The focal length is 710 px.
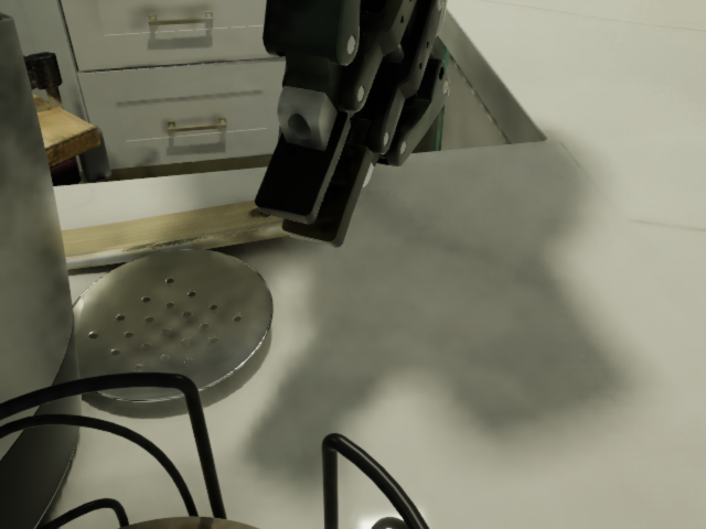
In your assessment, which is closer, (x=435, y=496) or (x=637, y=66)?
(x=435, y=496)

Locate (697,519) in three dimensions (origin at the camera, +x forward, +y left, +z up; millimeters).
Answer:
(226, -109, -81)

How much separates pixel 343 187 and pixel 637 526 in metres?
0.146

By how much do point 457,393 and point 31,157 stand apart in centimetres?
16.5

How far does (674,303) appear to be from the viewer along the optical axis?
305mm

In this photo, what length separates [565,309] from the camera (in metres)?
0.302

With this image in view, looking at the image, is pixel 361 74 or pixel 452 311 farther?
pixel 452 311

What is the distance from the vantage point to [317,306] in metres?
0.304

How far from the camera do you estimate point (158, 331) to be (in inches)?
11.40

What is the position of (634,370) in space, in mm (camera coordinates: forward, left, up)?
(275, -109, -41)

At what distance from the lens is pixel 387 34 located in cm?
23.2

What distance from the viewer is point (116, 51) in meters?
1.690

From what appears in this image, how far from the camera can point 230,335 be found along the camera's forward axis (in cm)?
28.3

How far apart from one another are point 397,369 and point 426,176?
0.141 meters

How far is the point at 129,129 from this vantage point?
1825 millimetres

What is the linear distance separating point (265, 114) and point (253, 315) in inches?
64.41

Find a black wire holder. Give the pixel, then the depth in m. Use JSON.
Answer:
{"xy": [145, 382], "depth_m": 0.160}

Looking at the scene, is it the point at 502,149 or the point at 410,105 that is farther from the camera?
the point at 502,149
